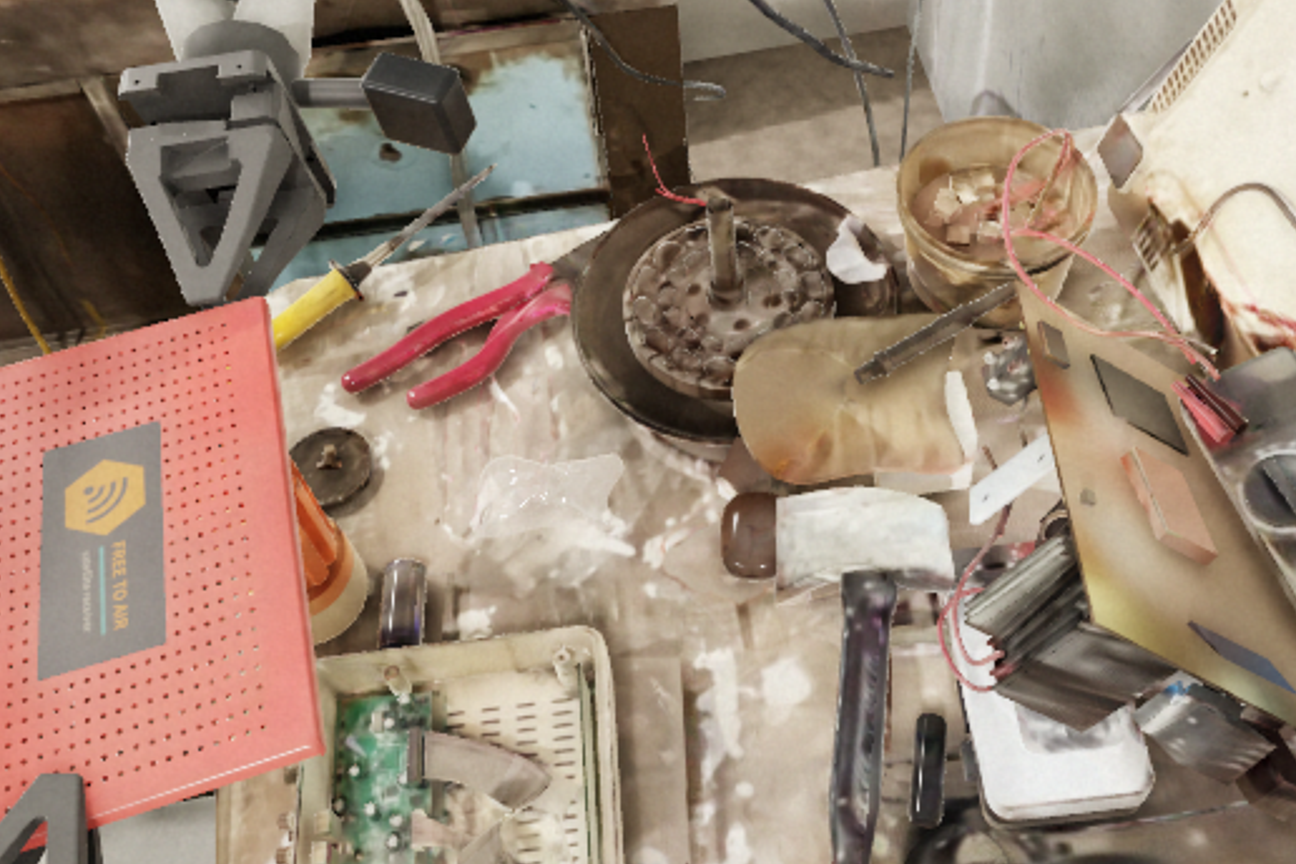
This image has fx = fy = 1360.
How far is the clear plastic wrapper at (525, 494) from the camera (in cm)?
78.0
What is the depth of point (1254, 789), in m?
0.62
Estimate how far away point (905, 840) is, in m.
0.65
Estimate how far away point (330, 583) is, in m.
0.70
